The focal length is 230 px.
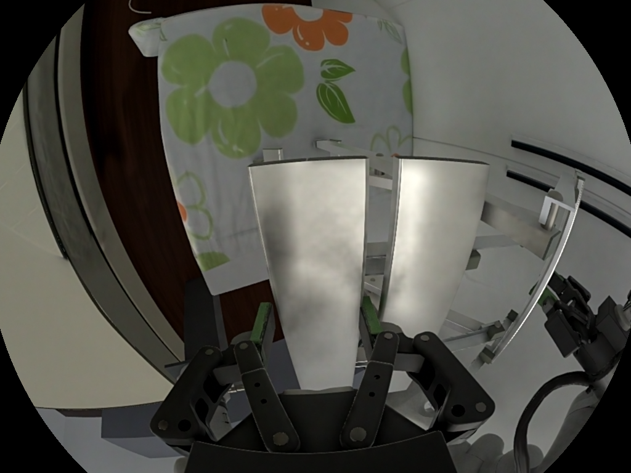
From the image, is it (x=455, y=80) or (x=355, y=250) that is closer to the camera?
(x=355, y=250)

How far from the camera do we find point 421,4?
0.296 meters

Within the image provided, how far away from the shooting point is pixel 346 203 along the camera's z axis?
102 mm

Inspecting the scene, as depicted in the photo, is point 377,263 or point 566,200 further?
point 377,263

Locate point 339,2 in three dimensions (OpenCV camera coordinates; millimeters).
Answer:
(89, -852, 505)

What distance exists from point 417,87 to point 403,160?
0.543 m

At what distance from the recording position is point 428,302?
0.439ft

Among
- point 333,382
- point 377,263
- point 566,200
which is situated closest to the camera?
point 566,200

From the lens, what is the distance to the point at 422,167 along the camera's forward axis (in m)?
0.092

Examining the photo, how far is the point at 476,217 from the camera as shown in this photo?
0.336 feet

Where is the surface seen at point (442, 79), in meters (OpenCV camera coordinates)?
(0.292, -0.361, 0.374)

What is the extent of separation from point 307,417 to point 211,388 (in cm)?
6.4

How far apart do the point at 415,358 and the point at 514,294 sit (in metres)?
0.486

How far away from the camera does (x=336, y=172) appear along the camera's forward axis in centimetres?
9.5

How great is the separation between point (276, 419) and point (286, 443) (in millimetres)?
11

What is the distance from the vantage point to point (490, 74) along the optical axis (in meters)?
0.266

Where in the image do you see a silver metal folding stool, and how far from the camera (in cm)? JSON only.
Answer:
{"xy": [311, 282], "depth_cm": 12.6}

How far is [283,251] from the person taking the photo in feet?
0.381
